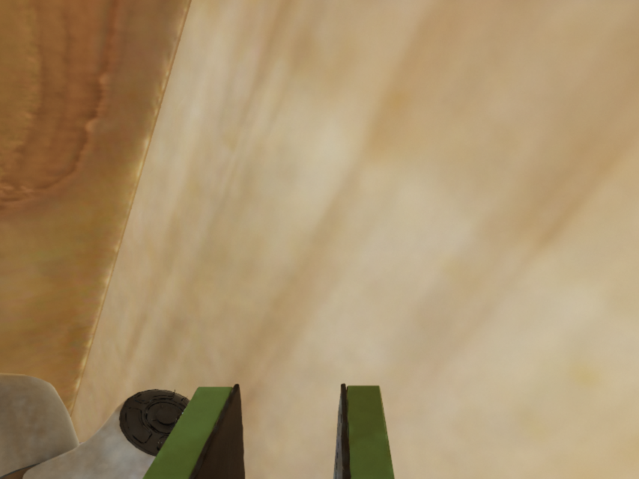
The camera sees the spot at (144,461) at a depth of 325 millimetres.
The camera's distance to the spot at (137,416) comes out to 346 millimetres.
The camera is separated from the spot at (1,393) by 356 millimetres.
